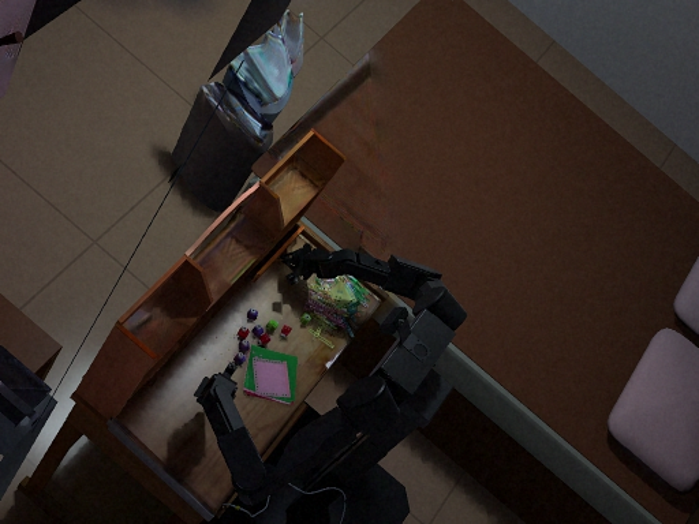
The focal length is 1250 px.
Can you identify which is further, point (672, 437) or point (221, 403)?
point (672, 437)

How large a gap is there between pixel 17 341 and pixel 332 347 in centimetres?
95.7

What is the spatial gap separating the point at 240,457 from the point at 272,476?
9.4 centimetres

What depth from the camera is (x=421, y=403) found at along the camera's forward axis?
342.0 cm

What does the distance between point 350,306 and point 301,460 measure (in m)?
0.842

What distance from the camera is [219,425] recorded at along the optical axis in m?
3.273

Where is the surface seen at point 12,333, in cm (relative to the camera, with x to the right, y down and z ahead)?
(-102.1, 21.7, 379.2)

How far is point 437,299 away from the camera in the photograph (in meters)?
3.465

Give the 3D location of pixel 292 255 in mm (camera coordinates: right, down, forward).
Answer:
(-174, -19, 3839)

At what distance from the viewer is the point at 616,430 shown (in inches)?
174.14

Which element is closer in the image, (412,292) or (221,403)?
(221,403)

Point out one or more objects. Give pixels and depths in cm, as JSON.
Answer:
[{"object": "pink paper square", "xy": [269, 378], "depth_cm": 370.4}, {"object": "yellow card", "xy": [339, 291], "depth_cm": 393.9}, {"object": "green sheet", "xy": [292, 374], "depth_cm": 374.7}]

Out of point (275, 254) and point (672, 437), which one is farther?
point (672, 437)

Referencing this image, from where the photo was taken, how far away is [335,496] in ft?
12.698

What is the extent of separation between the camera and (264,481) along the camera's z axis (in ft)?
10.352

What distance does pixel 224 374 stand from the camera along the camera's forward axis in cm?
348.1

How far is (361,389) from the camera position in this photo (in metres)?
3.258

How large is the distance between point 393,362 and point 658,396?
63.31 inches
